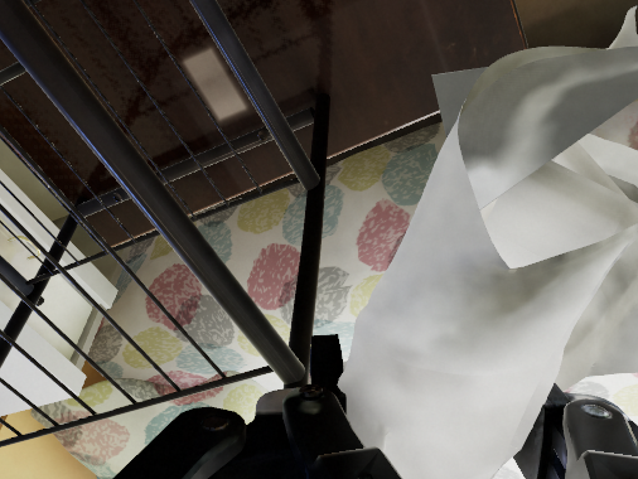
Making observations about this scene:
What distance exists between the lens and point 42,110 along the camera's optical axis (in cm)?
58.7

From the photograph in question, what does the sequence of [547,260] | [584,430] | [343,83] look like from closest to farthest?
[547,260], [584,430], [343,83]

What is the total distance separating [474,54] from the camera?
536 mm

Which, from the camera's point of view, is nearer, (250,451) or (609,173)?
(250,451)

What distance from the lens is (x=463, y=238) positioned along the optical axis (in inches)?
3.02

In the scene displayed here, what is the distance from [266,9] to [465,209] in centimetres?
48.4

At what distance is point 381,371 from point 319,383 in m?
0.023

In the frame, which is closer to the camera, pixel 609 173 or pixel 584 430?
pixel 584 430

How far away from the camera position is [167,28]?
0.530 meters

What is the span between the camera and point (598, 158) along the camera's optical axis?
147 millimetres

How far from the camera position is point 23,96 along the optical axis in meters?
0.578

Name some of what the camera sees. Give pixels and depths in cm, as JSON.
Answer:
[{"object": "black metal shoe rack", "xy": [58, 85], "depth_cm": 21.9}]

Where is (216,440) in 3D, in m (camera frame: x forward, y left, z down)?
(0.108, 0.018, 0.036)

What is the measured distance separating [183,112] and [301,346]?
1.065 ft

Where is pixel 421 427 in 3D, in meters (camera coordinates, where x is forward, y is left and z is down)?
(0.124, -0.021, 0.038)

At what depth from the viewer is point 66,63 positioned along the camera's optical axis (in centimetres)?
22.0

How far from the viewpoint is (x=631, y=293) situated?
0.475 feet

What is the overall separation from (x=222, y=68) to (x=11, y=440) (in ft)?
1.130
